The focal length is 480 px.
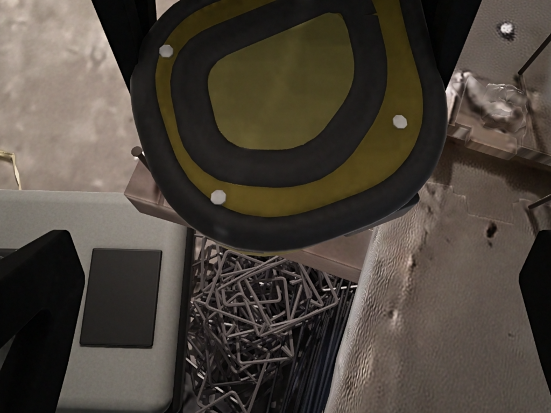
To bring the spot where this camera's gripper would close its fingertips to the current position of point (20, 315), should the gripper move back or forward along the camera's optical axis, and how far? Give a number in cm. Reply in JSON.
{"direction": "back", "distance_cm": 2.1}

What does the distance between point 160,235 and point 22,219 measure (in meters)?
0.305

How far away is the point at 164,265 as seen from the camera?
102.0 centimetres

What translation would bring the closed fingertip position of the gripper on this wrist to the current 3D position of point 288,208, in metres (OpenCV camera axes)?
(-0.003, -0.009, 0.008)

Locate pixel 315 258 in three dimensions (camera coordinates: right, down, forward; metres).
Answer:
(0.026, 0.035, 0.319)

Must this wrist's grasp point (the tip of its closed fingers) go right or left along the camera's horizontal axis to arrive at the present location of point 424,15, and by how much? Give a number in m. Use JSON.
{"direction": "right", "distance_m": 0.033}

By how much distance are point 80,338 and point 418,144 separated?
3.284ft

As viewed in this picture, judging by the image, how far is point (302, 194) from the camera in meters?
0.104

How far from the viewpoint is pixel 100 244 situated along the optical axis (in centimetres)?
103.1

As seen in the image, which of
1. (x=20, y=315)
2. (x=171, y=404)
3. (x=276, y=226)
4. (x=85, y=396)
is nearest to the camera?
(x=20, y=315)

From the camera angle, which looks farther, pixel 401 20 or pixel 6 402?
pixel 401 20

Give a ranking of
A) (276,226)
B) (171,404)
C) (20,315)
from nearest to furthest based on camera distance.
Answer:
(20,315) → (276,226) → (171,404)

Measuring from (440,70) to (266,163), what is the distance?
48 mm

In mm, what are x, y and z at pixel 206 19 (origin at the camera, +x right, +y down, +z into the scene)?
(-17, -45, 115)

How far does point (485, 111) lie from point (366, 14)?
146 mm

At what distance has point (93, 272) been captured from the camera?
1.007m

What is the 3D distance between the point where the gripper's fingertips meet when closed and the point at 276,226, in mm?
10

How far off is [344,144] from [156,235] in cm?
97.3

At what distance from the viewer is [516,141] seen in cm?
23.3

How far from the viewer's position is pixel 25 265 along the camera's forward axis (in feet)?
0.245

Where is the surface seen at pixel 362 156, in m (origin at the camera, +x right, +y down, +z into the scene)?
(0.020, -0.011, 0.107)

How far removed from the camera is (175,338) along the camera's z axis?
100.9 centimetres

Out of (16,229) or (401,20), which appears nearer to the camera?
(401,20)

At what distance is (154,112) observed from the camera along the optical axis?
108 mm

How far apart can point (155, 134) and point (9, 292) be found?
0.155 ft

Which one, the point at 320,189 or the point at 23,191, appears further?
the point at 23,191

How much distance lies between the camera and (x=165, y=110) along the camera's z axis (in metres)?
0.108
